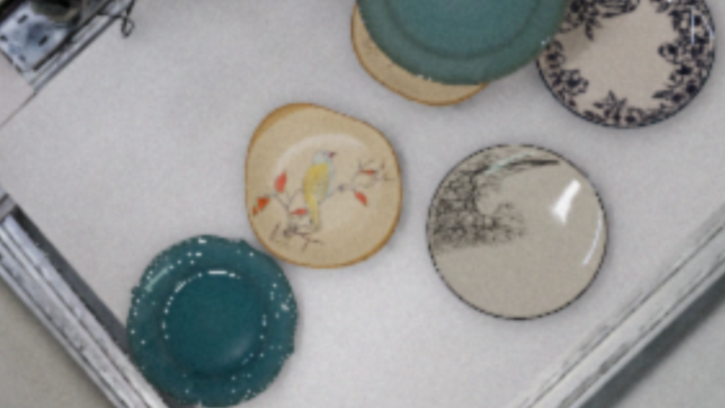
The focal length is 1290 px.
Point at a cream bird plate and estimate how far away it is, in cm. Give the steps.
Position in the image: (328, 179)
Opposite edges: (323, 105), (323, 268)
Span in the image = 268 − 105 = 163 px
Physical span ≈ 20.3 cm
Distance from the camera = focal length × physical span ÷ span in the image = 1290 × 20.3 ÷ 163 = 160.7 cm
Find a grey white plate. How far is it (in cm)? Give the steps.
Position in the image: (530, 223)
Opposite edges: (452, 168), (580, 295)
Span in the image = √((580 − 452)² + (295 − 168)²) = 180 px
Physical span ≈ 21.6 cm
Distance from the camera = focal length × physical span ÷ span in the image = 1290 × 21.6 ÷ 180 = 154.8 cm
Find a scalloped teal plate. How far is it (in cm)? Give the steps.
Position in the image: (189, 336)
Opposite edges: (126, 321), (296, 321)
Span in the image = 296 − 126 = 170 px
Physical span ≈ 21.2 cm
Distance from the camera = focal length × physical span ÷ span in the image = 1290 × 21.2 ÷ 170 = 160.9 cm
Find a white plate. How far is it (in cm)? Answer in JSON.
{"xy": [643, 63], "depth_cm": 159.7}
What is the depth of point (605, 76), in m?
1.601
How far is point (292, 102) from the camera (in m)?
1.653
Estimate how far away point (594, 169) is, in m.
1.595
